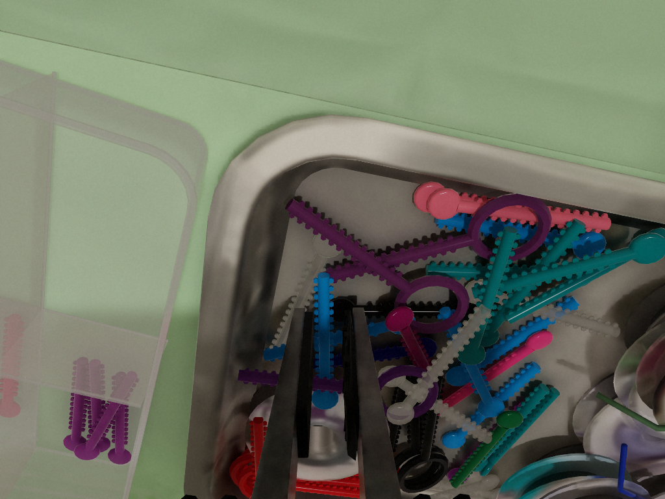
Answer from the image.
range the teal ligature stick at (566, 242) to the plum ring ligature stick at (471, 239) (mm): 31
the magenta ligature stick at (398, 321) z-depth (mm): 170
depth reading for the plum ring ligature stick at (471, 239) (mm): 160
